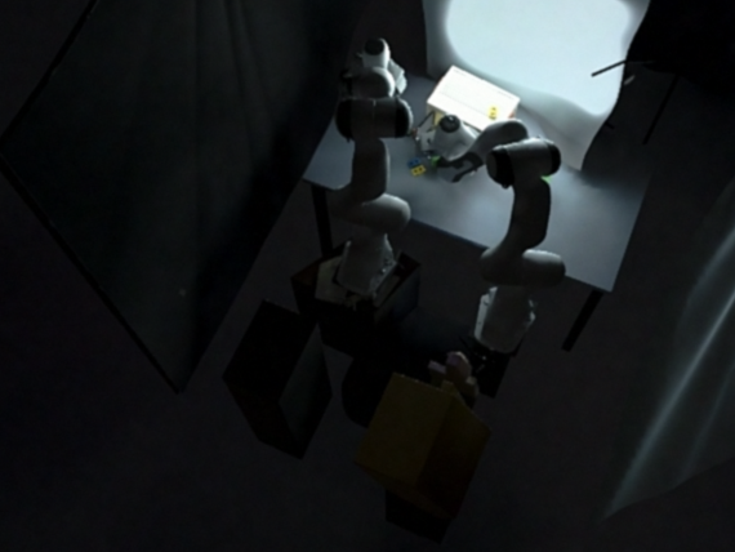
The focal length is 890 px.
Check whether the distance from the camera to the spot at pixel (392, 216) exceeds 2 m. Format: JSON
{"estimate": true}
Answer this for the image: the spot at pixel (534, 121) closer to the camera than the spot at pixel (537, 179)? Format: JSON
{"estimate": false}
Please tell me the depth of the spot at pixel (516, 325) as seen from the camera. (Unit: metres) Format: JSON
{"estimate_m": 2.87}
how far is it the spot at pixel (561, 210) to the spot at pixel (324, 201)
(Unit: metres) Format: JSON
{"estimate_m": 0.90}
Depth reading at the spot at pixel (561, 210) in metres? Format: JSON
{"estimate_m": 3.14}
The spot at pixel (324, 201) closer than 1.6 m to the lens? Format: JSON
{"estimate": false}
